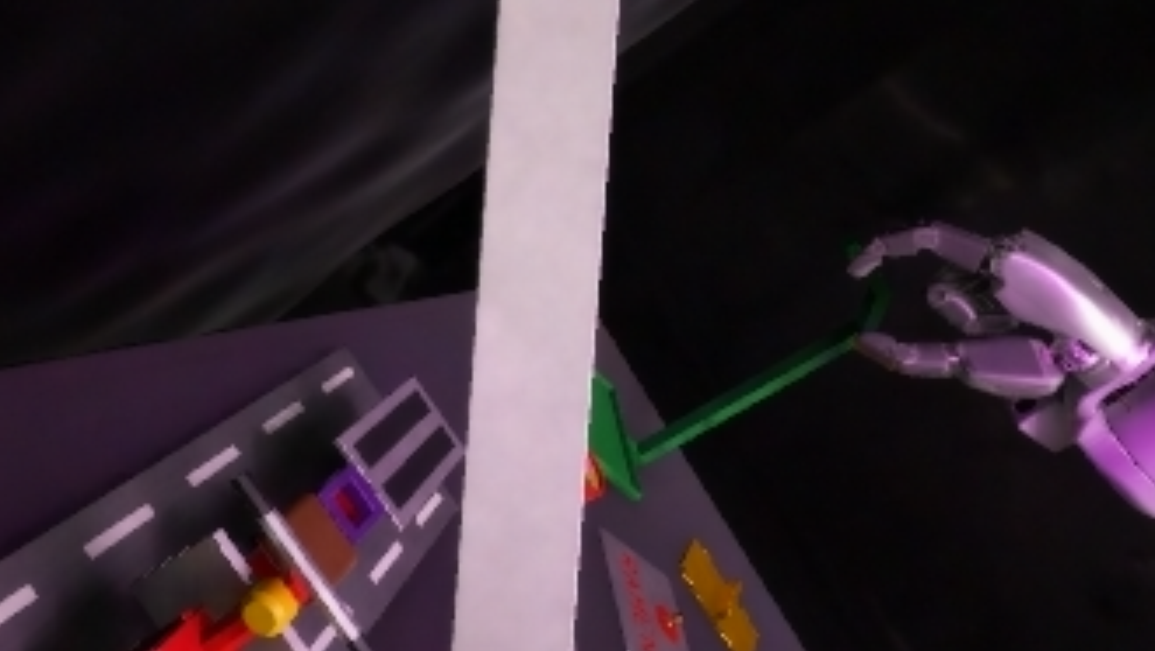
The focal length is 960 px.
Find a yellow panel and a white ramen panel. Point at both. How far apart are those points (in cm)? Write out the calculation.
Yellow panel: at (722, 607), depth ≈ 80.6 cm
White ramen panel: at (645, 600), depth ≈ 70.7 cm
Offset across the image ≈ 8.8 cm
Depth offset = 80.6 − 70.7 = 9.9 cm
Distance = √(offset across the image² + depth offset²) = √(8.8² + 9.9²) = 13.2 cm
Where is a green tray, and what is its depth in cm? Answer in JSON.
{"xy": [607, 442], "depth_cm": 82.4}
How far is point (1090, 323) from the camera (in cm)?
60.2
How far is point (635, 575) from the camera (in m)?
0.716
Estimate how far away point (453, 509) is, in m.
0.541
